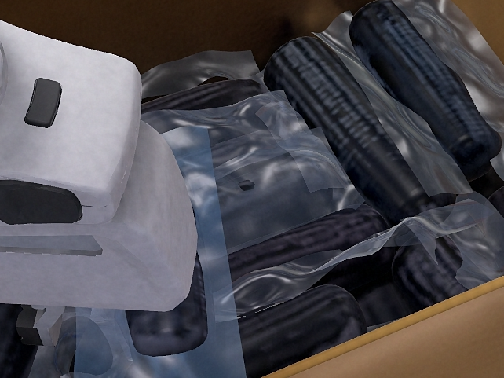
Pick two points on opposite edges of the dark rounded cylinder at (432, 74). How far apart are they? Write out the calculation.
Real size ≈ 6.5 cm
Endpoints: (397, 100), (483, 38)
Size in the image = √((483 − 397)² + (100 − 38)²) = 106 px
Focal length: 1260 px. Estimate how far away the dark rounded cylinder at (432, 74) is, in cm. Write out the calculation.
Depth = focal length × real size ÷ size in the image = 1260 × 6.5 ÷ 106 = 77.3 cm
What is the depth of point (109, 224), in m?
0.45
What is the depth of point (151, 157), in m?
0.47
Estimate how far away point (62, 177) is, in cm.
42.3
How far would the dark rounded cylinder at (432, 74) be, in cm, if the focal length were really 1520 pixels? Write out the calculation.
Depth = focal length × real size ÷ size in the image = 1520 × 6.5 ÷ 106 = 93.2 cm
